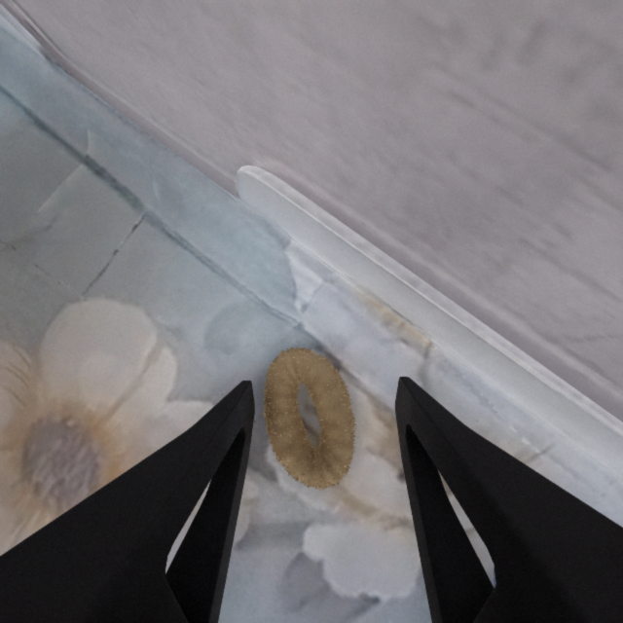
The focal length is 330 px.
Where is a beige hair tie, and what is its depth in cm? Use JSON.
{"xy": [281, 423], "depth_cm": 11.1}
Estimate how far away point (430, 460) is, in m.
0.10
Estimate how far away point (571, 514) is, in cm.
5.0
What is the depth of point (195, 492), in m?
0.07
